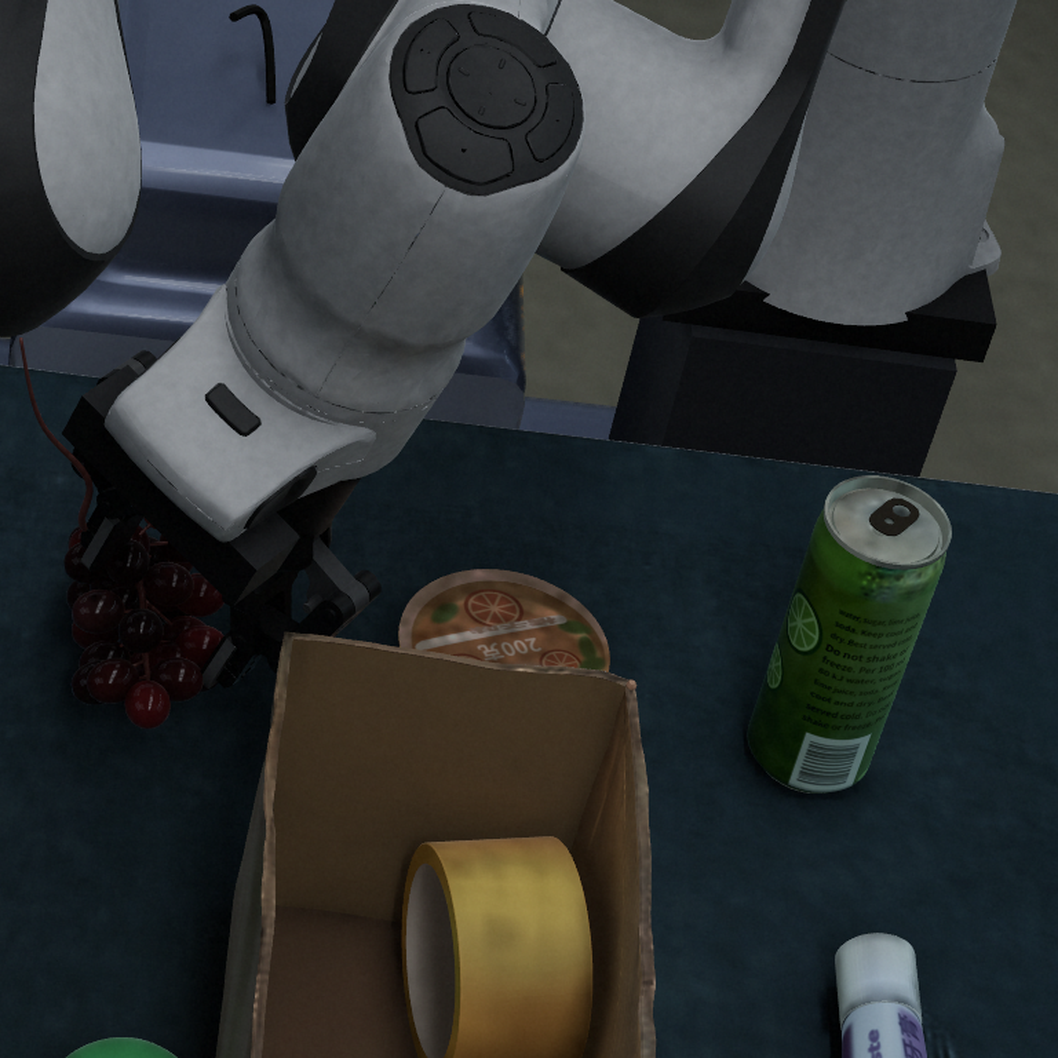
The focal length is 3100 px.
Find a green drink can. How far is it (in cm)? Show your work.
Position in the image: (872, 537)
Endpoints: (797, 790), (900, 481)
Apparent size = √((900 - 797)² + (790 - 481)²) = 326 px
Actual size ≈ 14.7 cm
Distance = focal length · actual size / apparent size = 3100 · 14.7 / 326 = 139.8 cm
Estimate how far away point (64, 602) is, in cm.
136.1
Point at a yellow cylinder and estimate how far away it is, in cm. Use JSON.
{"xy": [502, 955], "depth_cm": 114.5}
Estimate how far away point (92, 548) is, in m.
1.272
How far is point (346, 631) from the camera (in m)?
1.379
